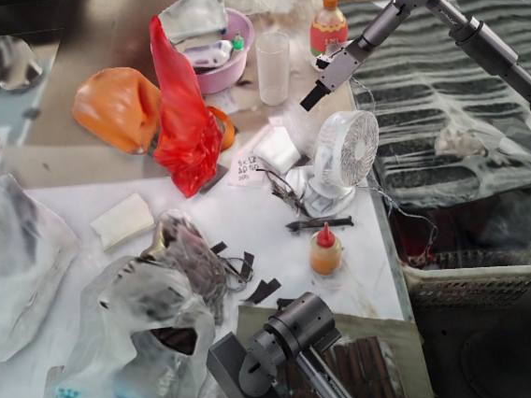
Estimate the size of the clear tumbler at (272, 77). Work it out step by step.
Actual size ≈ 19.5 cm
Opposite edges: (272, 31), (272, 105)
Size in pixels = 105 − 31 = 74 px
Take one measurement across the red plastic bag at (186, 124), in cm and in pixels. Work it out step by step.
Actual size ≈ 38.7 cm
Opposite edges: (184, 39), (189, 198)
Size in pixels = √((189 − 184)² + (198 − 39)²) = 159 px
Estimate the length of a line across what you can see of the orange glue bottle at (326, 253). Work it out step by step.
Actual size ≈ 6.3 cm
Opposite edges: (308, 253), (342, 253)
Size in pixels = 342 − 308 = 34 px
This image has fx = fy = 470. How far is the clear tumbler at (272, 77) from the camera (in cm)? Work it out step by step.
Depth = focal length × actual size / size in pixels = 470 × 19.5 / 74 = 123.9 cm
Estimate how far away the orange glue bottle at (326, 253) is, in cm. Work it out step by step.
Depth = focal length × actual size / size in pixels = 470 × 6.3 / 34 = 87.1 cm
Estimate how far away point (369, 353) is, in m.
0.838
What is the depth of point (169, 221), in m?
1.047
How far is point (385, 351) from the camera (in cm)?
83.6
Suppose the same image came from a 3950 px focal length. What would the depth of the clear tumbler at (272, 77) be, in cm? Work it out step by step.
Depth = focal length × actual size / size in pixels = 3950 × 19.5 / 74 = 1040.9 cm
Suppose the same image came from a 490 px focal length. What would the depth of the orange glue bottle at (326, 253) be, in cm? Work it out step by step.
Depth = focal length × actual size / size in pixels = 490 × 6.3 / 34 = 90.8 cm
